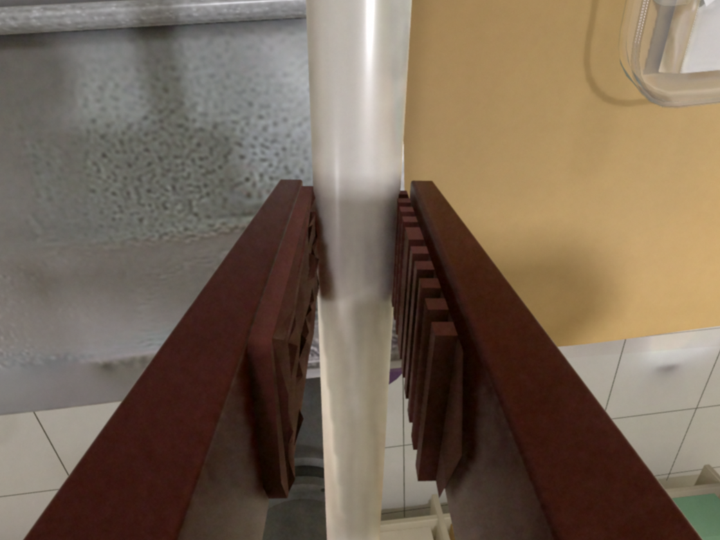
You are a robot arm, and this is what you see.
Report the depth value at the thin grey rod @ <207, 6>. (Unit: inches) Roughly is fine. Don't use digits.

seven inches

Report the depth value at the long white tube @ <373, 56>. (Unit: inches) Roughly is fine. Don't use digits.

two inches

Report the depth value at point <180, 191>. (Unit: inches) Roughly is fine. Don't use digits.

nine inches

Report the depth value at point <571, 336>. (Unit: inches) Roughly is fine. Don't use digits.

eleven inches

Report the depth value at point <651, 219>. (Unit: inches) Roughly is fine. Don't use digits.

ten inches

